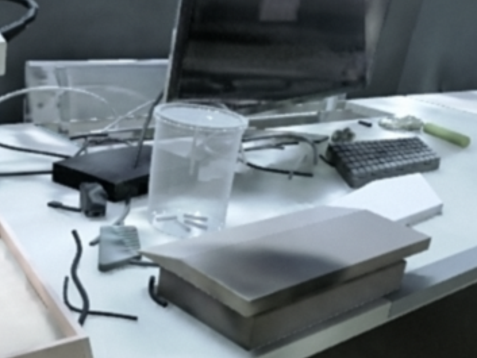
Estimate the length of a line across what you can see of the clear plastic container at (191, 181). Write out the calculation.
Physical size ≈ 9.5 cm
Endpoints: (150, 175), (230, 187)
Size in pixels = √((230 - 150)² + (187 - 175)²) = 81 px
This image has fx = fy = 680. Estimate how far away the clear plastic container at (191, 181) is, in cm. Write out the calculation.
Distance from the camera = focal length × physical size / size in pixels = 680 × 9.5 / 81 = 79.8 cm
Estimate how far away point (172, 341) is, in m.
0.59
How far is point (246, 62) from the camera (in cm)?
100.0
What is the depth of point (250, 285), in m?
0.58
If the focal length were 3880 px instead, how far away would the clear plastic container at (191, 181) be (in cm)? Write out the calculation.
Distance from the camera = focal length × physical size / size in pixels = 3880 × 9.5 / 81 = 455.1 cm
